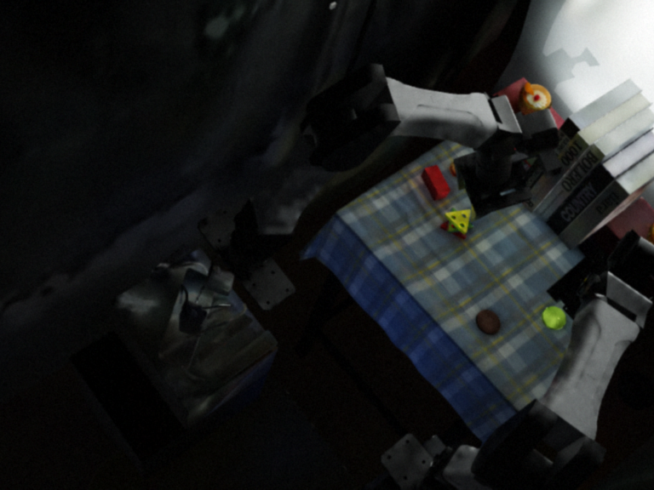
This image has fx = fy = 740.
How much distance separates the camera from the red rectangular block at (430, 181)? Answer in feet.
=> 4.6
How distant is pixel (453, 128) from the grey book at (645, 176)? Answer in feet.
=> 1.5
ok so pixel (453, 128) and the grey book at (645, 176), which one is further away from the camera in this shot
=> grey book at (645, 176)
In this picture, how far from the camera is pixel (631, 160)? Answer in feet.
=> 4.2
